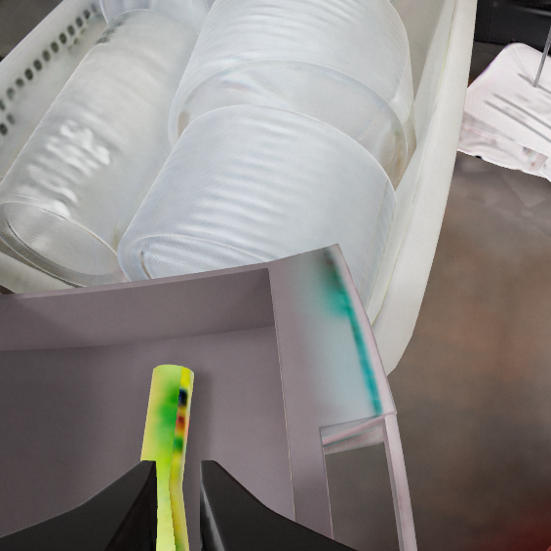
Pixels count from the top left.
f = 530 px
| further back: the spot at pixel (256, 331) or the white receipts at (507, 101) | white receipts at (507, 101) |
